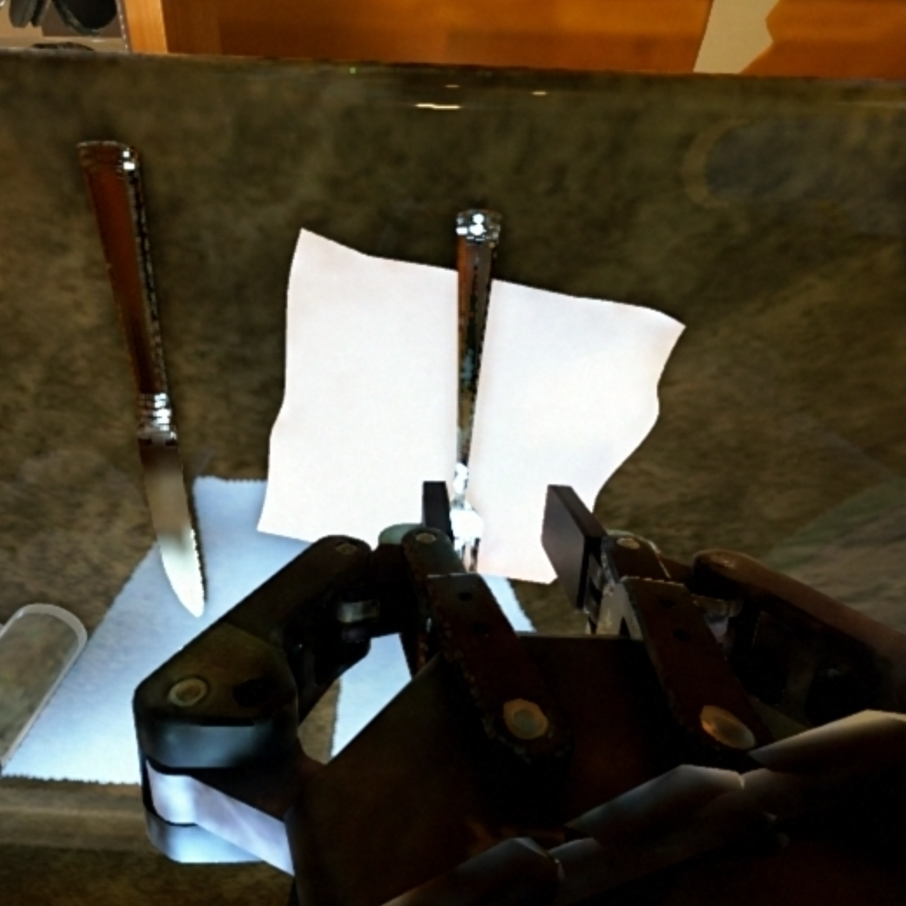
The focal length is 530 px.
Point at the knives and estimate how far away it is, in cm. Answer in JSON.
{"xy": [168, 480], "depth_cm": 25.4}
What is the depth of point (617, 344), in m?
0.219
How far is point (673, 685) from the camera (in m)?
0.074
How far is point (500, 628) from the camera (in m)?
0.085
